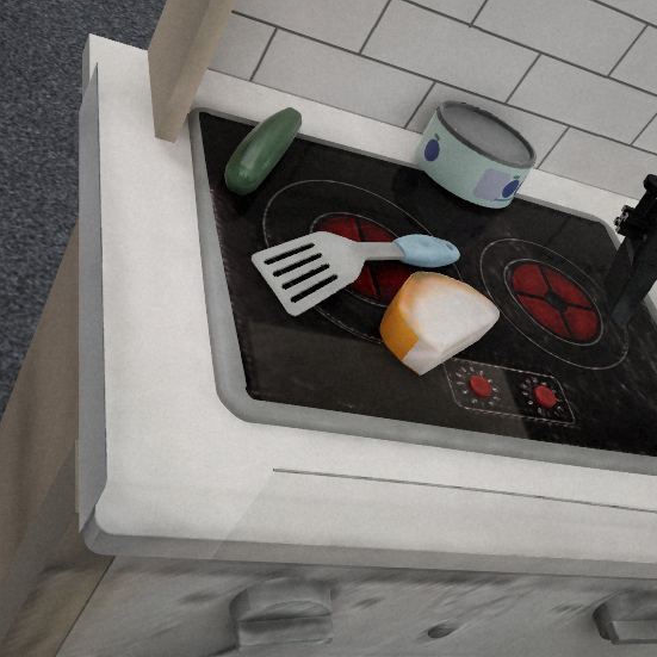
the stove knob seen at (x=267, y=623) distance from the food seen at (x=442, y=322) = 144 mm
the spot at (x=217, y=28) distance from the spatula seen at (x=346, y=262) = 116 mm
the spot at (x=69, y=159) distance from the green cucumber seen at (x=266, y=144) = 866 mm
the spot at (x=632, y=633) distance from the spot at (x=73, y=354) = 320 mm
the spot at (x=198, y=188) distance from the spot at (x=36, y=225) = 761 mm
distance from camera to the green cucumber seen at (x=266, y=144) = 436 mm
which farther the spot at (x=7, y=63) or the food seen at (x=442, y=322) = the spot at (x=7, y=63)
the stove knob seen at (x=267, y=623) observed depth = 375 mm
